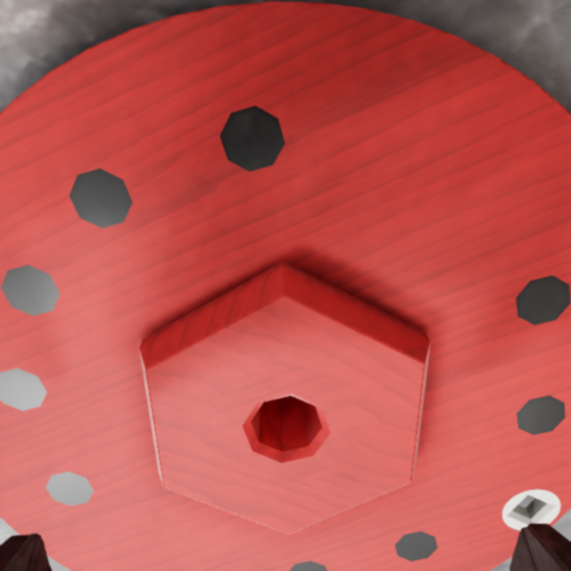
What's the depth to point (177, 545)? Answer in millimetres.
Close to 146 millimetres.

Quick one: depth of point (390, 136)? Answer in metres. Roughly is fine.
Its depth is about 0.10 metres.

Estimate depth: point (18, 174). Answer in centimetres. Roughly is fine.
Estimated at 10 centimetres.

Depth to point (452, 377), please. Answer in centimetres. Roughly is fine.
Somewhere near 12 centimetres.

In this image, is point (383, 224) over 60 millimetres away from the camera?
yes

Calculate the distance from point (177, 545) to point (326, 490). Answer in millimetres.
Around 49 millimetres.

